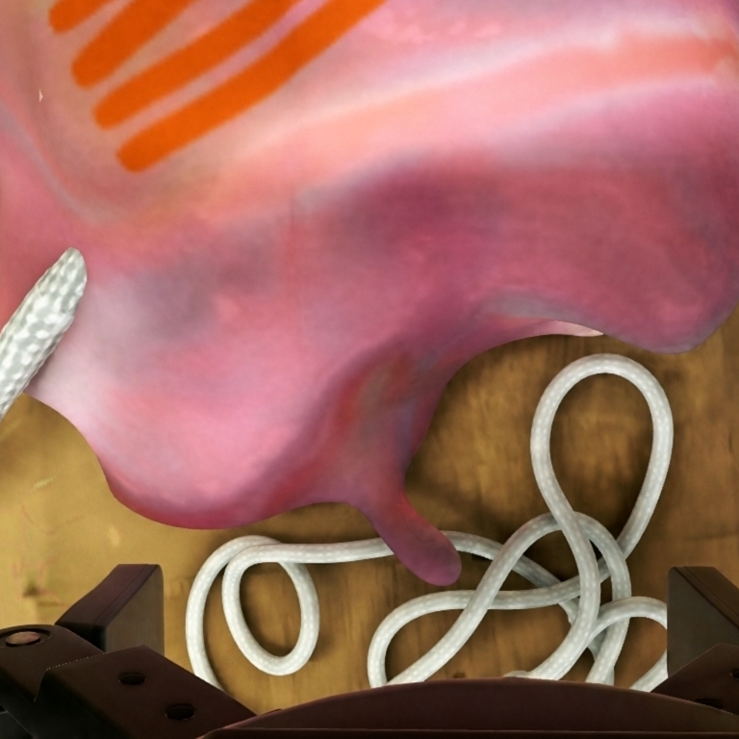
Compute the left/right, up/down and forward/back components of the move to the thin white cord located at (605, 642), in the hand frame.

To get to the thin white cord located at (605, 642): 6.0 centimetres to the right, 4.9 centimetres down and 11.2 centimetres forward.

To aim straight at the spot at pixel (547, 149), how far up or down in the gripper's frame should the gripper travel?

Go 8.8 centimetres up.

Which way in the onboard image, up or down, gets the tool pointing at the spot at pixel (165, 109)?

Up from the camera's view.

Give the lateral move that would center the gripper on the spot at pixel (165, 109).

It comes to 5.5 centimetres to the left.

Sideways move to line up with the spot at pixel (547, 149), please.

Around 3.1 centimetres to the right.

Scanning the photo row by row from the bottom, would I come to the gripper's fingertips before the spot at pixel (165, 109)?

Yes.

